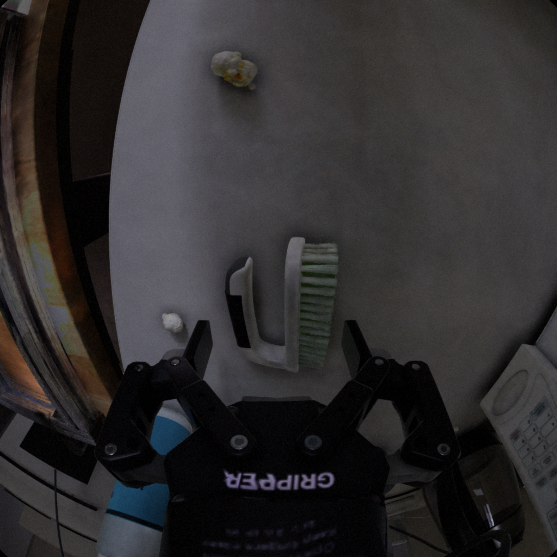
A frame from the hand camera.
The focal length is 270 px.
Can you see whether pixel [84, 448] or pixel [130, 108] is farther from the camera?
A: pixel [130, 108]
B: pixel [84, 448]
B
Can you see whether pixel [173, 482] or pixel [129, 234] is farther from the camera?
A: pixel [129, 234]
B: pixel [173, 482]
A
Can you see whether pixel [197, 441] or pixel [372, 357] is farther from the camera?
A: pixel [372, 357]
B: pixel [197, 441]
A
